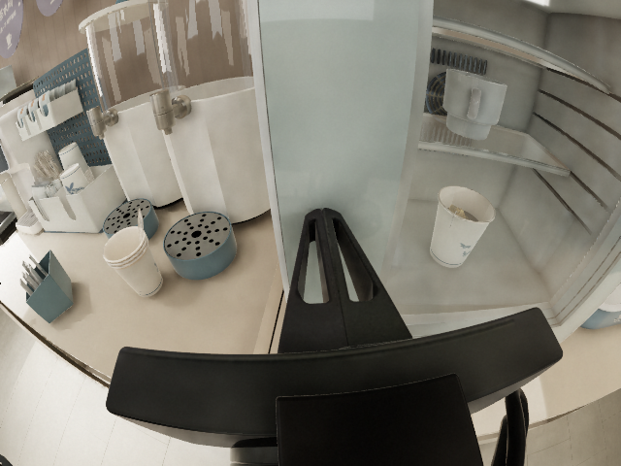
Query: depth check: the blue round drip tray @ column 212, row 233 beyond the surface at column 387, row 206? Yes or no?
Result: yes
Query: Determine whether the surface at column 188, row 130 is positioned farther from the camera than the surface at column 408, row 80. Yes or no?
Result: yes
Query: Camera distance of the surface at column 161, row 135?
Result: 42.9 centimetres
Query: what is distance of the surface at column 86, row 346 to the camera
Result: 27.8 centimetres
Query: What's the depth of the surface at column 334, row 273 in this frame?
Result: 8.2 centimetres
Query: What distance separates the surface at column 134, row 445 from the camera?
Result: 75.0 centimetres
